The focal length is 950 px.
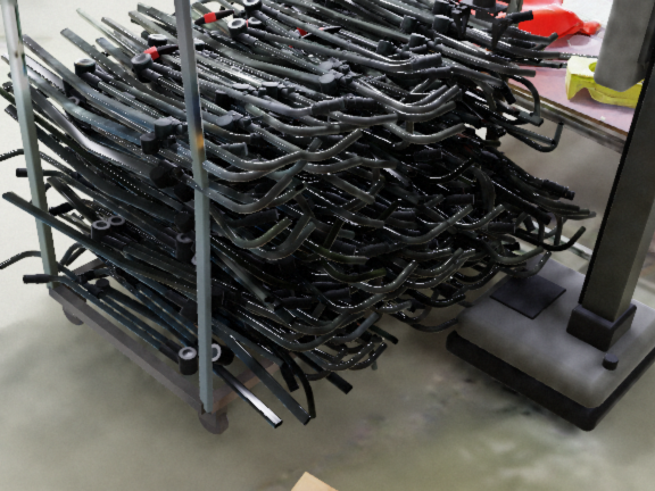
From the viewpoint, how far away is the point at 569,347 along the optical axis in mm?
2688

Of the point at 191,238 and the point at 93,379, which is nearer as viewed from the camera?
the point at 191,238

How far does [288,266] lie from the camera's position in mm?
2354

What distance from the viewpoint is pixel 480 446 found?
2.616 meters

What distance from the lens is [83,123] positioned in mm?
2318

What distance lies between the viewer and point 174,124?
2.086 m

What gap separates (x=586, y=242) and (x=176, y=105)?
182.1 centimetres

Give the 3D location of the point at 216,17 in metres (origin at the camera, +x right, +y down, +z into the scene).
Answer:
(-0.309, -0.636, 2.645)

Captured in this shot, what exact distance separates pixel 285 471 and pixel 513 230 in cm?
89.8

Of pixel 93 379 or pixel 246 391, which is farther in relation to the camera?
pixel 93 379

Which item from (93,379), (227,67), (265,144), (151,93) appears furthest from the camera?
(93,379)

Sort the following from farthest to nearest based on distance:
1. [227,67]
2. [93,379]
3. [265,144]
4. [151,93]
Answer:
[93,379], [227,67], [151,93], [265,144]

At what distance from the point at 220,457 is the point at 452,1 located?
1453 millimetres

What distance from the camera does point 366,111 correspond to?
2.292 metres

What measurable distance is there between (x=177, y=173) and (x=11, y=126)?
202.3 centimetres

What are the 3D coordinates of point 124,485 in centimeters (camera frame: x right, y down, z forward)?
(-51.5, 61.0, 239.8)

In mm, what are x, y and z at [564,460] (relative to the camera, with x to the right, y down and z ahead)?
(639, 582, 2598)

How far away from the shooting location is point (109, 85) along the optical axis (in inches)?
89.09

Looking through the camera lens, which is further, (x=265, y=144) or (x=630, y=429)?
(x=630, y=429)

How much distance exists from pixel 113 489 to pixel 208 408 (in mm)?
312

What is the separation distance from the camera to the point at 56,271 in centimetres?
274.7

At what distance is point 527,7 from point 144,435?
1984mm

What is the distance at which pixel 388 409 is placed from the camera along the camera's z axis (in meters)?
2.699
